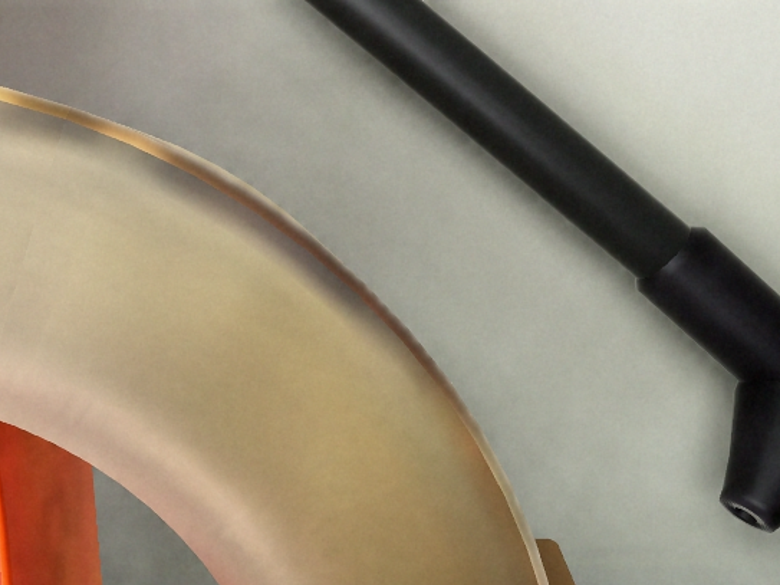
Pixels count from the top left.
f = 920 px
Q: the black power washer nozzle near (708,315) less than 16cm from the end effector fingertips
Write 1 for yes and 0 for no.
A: 1
